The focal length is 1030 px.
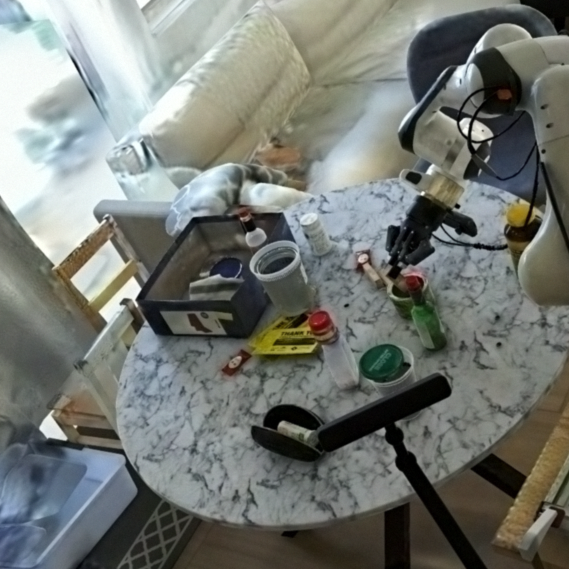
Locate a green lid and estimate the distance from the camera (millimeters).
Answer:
(384,354), 1934 millimeters

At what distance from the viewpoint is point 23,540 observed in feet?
9.968

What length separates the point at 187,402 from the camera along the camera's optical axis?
224.0 centimetres

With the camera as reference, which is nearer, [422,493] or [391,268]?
[422,493]

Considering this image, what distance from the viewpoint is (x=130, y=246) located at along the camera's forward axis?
3377mm

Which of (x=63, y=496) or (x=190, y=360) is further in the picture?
(x=63, y=496)

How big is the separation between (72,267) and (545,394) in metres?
1.757

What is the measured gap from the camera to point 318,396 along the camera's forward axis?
210.5cm

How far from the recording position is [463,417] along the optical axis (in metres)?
1.922

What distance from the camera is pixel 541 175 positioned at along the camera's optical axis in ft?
9.404

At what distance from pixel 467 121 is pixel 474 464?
69.5 cm

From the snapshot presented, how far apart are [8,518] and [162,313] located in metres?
1.159

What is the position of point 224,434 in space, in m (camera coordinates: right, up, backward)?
(-0.124, -0.307, -2.122)

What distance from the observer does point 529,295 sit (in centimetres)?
158.8

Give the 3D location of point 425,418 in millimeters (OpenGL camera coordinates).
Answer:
(265, -252, -1953)

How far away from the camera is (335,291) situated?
7.686 feet

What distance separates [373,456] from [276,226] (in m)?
0.690

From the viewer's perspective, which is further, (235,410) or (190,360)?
(190,360)

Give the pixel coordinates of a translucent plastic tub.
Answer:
(288, 282)
